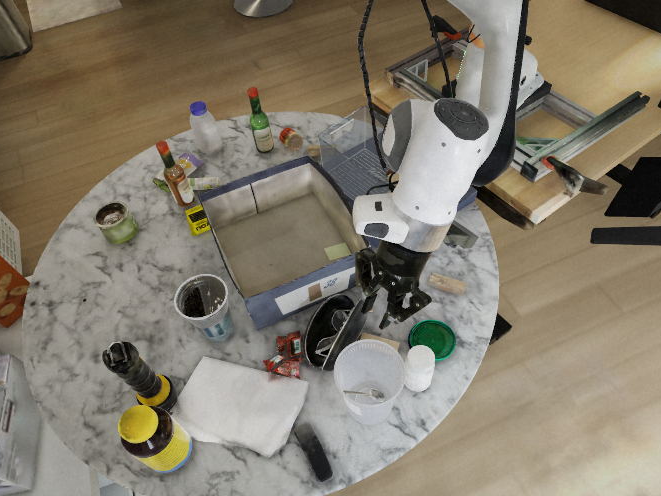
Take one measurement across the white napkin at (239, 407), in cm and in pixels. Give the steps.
True span ≈ 22.7 cm
Endpoints: (180, 393), (293, 421)
Apparent span = √((293 − 180)² + (421 − 393)²) = 116 px
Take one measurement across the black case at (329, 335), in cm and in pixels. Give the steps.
True span ≈ 16.1 cm
Endpoints: (313, 366), (350, 298)
Apparent span = √((350 − 313)² + (366 − 298)²) = 77 px
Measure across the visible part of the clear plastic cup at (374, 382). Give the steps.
True span ≈ 14.2 cm
Endpoints: (355, 342), (389, 413)
Apparent span = √((389 − 355)² + (413 − 342)²) = 79 px
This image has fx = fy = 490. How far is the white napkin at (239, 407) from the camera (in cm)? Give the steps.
Distance = focal length × true span / apparent span = 490 × 22.7 / 116 = 95.9 cm
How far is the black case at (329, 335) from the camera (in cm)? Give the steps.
Distance = focal length × true span / apparent span = 490 × 16.1 / 77 = 102.5 cm
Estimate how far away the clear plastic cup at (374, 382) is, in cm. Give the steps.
Distance = focal length × true span / apparent span = 490 × 14.2 / 79 = 88.1 cm
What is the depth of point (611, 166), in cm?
113.6
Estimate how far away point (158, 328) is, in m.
1.021
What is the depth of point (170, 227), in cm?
117.7
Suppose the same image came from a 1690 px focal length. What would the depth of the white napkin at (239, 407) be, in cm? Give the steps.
Distance = focal length × true span / apparent span = 1690 × 22.7 / 116 = 330.7 cm
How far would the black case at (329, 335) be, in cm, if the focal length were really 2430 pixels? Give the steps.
Distance = focal length × true span / apparent span = 2430 × 16.1 / 77 = 508.1 cm
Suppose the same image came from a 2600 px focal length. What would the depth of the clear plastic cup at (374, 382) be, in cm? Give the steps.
Distance = focal length × true span / apparent span = 2600 × 14.2 / 79 = 467.3 cm
